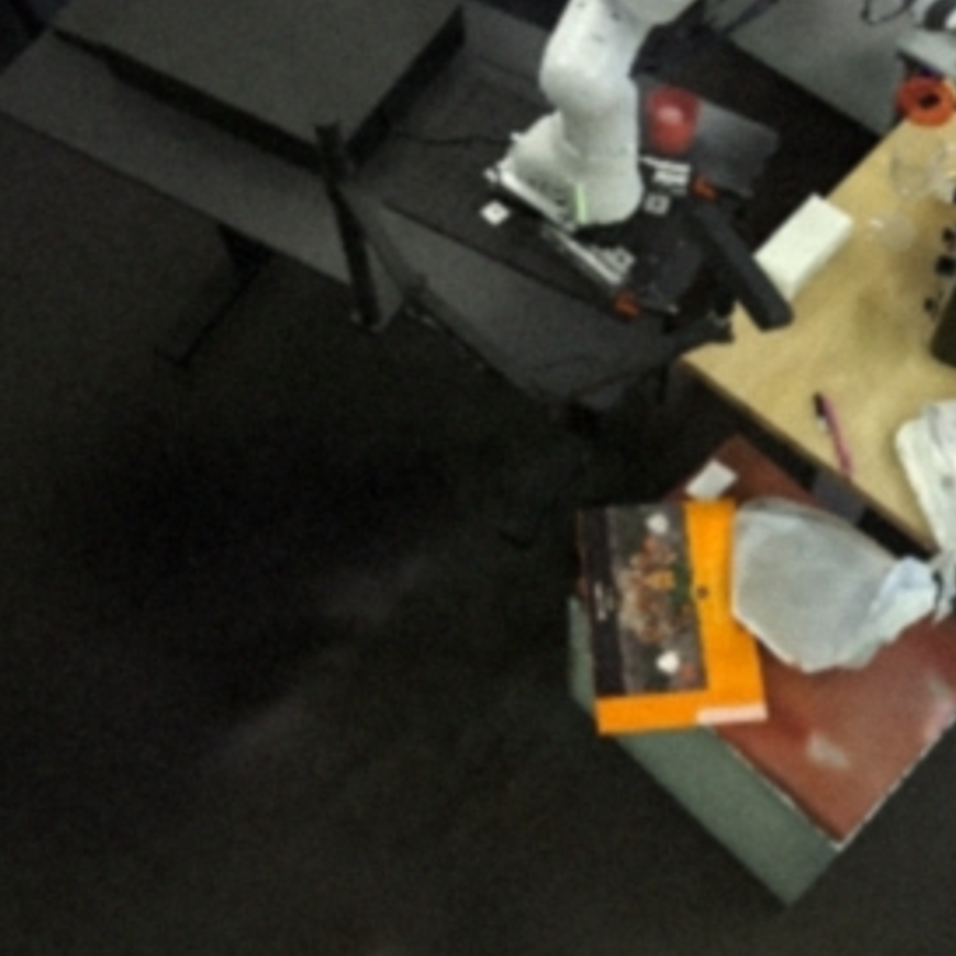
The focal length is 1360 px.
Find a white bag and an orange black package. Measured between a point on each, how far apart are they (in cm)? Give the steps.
White bag: at (814, 597), depth ≈ 200.7 cm
Orange black package: at (670, 569), depth ≈ 209.2 cm
Difference across the image ≈ 21.1 cm
Depth difference = 209.2 − 200.7 = 8.5 cm
Straight-line distance = √(difference across the image² + depth difference²) = √(21.1² + 8.5²) = 22.7 cm
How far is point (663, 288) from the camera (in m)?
2.132
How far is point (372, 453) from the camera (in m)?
2.844
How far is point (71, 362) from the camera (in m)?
2.921
